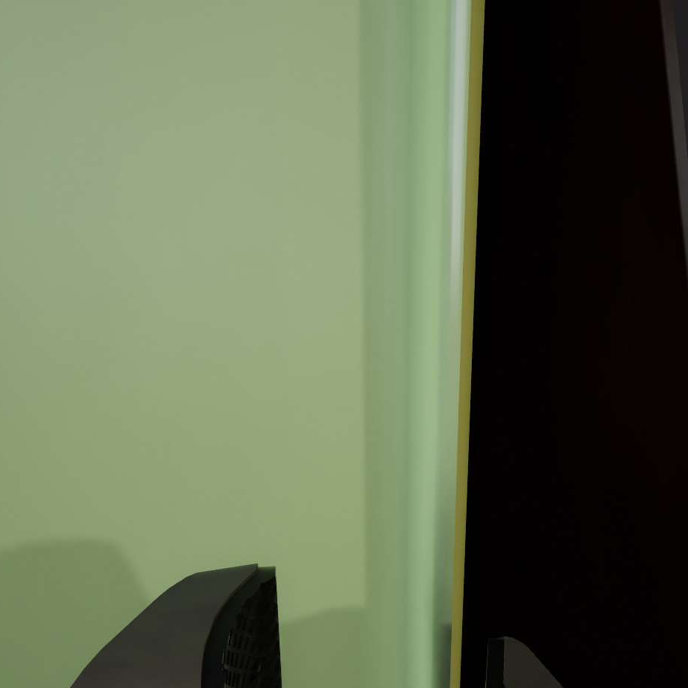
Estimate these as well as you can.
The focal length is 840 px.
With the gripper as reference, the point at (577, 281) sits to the right.
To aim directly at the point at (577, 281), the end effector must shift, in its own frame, up.
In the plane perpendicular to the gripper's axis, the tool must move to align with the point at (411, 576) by 0.5 centimeters to the right and 0.2 centimeters up.
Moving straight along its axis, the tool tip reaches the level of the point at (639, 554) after 1.0 centimeters.
